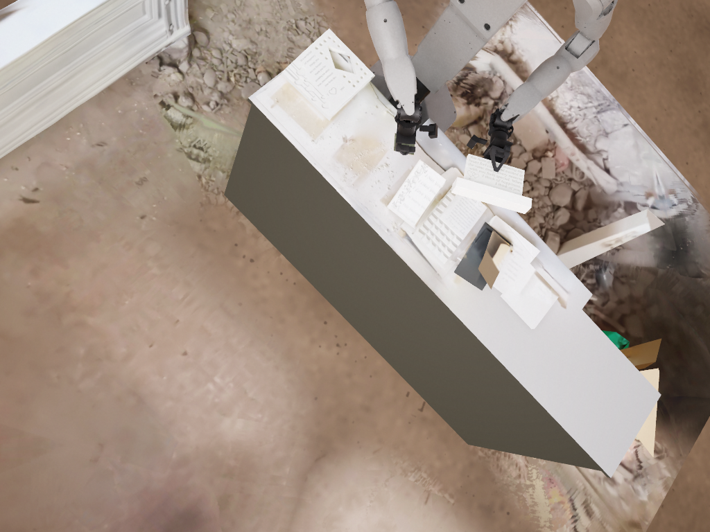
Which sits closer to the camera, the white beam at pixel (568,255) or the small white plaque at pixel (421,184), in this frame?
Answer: small white plaque
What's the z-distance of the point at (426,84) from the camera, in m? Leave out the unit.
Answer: 2.3
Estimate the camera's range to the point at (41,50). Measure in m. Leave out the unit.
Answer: 2.0
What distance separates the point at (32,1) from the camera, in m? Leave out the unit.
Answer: 2.0
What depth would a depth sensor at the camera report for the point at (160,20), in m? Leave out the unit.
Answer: 2.5
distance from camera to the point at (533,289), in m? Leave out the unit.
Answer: 2.0
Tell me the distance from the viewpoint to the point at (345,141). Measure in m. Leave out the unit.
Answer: 1.9
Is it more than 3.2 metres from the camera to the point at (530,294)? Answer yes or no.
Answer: No.
